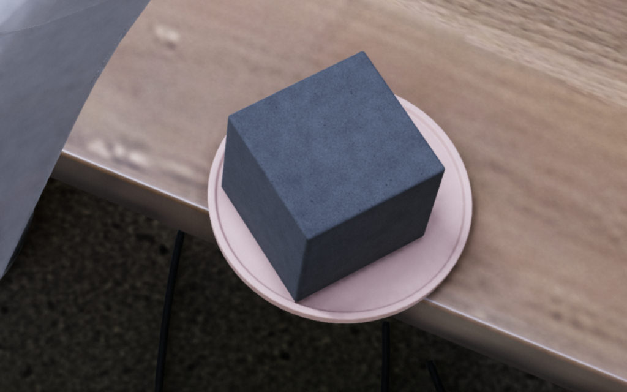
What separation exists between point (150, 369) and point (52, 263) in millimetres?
124

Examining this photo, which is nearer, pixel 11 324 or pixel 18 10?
pixel 18 10

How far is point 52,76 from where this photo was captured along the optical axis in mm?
387

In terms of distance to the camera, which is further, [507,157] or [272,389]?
[272,389]

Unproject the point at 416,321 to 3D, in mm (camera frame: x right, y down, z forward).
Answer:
(37, 45, 701)

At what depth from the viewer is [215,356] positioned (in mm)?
1588

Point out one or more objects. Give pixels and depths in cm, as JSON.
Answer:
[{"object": "dark block", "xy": [357, 165], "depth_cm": 64.0}]

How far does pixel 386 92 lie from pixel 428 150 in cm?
2.6

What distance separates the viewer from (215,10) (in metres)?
0.73

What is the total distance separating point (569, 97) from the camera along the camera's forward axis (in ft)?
2.38

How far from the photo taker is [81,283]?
5.270 ft

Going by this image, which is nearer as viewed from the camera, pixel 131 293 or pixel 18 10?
pixel 18 10

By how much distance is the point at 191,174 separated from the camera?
69.8 cm

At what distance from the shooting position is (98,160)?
2.287 ft

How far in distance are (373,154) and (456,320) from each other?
0.08 metres

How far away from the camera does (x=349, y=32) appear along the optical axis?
0.73 metres

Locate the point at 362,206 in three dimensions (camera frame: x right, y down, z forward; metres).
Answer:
(0.016, 0.003, 0.634)

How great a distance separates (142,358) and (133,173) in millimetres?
899
